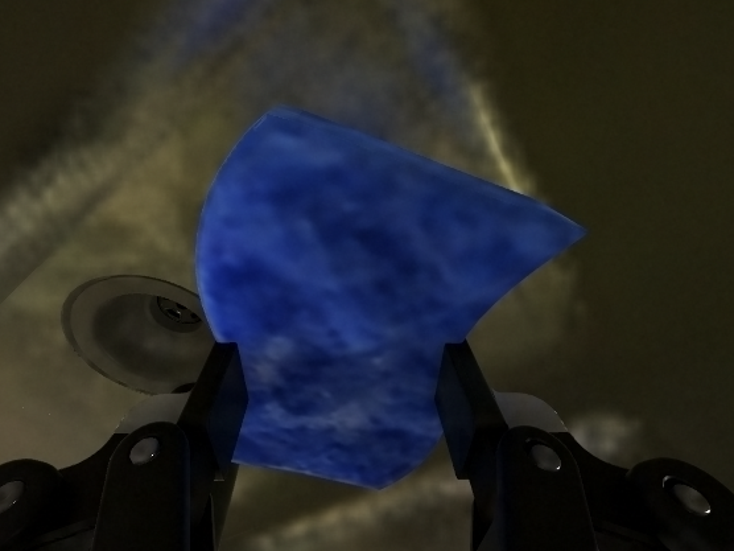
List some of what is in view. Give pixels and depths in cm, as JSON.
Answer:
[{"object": "blue sponge", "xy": [343, 381], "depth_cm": 8.7}]

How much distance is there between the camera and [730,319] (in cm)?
10.5

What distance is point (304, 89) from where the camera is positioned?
0.138 meters

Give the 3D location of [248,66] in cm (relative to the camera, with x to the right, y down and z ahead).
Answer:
(-5.0, -8.7, 12.9)

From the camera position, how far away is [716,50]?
63 mm

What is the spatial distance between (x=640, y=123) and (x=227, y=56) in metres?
0.141

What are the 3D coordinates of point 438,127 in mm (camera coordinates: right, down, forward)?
(32, -69, 152)

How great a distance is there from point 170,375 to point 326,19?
263mm

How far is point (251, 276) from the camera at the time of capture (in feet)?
0.222

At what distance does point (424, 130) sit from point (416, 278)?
0.352ft

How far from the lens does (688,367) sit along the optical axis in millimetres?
147

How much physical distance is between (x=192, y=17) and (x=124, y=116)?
5.1 centimetres

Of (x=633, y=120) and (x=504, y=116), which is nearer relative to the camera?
(x=633, y=120)

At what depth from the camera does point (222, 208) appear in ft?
0.194

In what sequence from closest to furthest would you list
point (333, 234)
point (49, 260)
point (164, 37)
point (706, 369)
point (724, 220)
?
1. point (333, 234)
2. point (724, 220)
3. point (164, 37)
4. point (706, 369)
5. point (49, 260)

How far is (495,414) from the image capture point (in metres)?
0.065

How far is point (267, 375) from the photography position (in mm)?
84

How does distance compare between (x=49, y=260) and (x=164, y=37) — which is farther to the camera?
(x=49, y=260)
